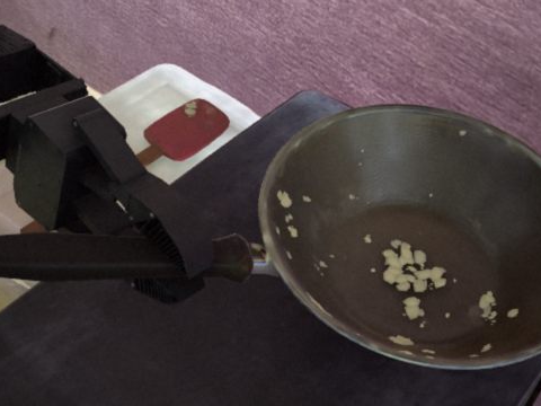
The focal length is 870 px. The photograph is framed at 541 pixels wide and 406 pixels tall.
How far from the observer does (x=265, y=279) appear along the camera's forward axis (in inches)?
27.74

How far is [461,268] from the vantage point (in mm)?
682

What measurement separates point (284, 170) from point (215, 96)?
0.345 meters

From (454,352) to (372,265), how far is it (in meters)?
0.104

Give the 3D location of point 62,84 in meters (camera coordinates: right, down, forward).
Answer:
(-0.152, -0.087, 0.647)

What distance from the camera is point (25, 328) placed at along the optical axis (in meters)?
0.657

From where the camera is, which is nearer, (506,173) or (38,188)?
(38,188)

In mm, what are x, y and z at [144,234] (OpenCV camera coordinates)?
(-81, 20, 568)

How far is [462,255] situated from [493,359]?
0.486 ft

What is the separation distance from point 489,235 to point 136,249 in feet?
0.970

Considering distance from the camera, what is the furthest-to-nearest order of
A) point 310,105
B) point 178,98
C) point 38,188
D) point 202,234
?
point 178,98, point 310,105, point 38,188, point 202,234

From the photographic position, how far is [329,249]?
680 mm

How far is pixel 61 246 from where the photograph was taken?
0.539 m

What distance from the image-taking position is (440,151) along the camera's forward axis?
716 mm

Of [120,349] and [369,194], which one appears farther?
[369,194]

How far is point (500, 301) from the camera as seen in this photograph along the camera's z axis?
0.658 meters

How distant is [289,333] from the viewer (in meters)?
0.670
